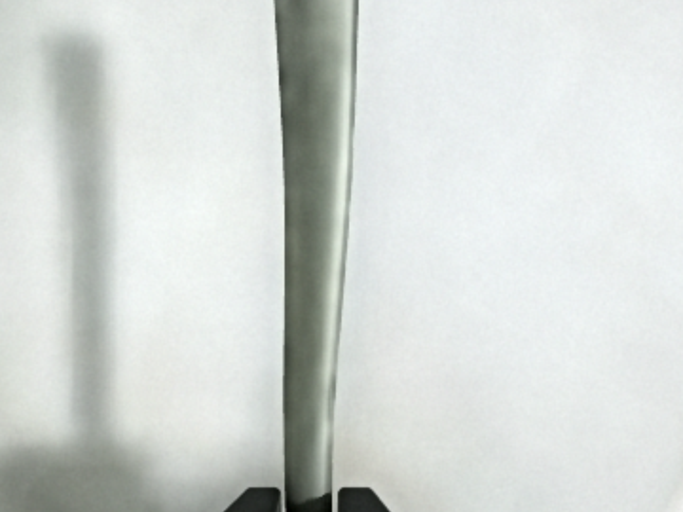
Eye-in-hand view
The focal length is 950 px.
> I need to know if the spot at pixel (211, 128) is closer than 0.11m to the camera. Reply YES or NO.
NO
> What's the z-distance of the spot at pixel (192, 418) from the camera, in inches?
6.6in
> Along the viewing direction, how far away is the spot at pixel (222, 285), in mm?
171mm
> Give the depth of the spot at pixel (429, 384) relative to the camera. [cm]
16.8cm
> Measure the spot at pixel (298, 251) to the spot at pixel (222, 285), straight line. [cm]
5.8cm
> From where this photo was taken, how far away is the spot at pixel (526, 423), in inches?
6.6in
